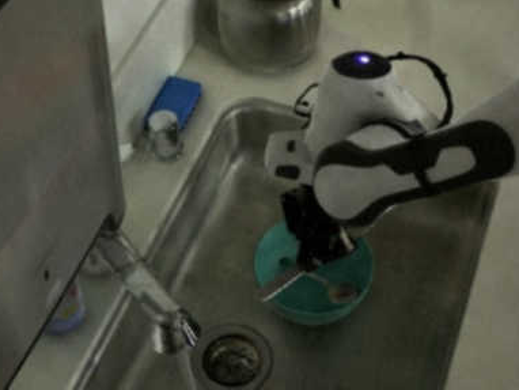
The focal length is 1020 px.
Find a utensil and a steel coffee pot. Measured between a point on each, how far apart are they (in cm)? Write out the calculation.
Utensil: pixel (288, 275), depth ≈ 140.9 cm
Steel coffee pot: pixel (277, 10), depth ≈ 152.5 cm
Gap across the image ≈ 38.3 cm
Depth gap = 152.5 − 140.9 = 11.6 cm
Straight-line distance = √(gap across the image² + depth gap²) = √(38.3² + 11.6²) = 40.0 cm
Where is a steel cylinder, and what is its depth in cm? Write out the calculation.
Location: (167, 135)
Edges: (165, 110), (165, 164)
Size in the image = 164 − 110 = 54 px
Physical size ≈ 8.0 cm
Distance from the camera = focal length × physical size / size in the image = 1020 × 8.0 / 54 = 151.1 cm
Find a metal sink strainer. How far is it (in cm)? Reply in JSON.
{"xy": [238, 368], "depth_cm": 145.6}
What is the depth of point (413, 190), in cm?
105.7
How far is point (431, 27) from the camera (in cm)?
167.9
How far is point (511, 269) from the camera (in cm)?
134.9
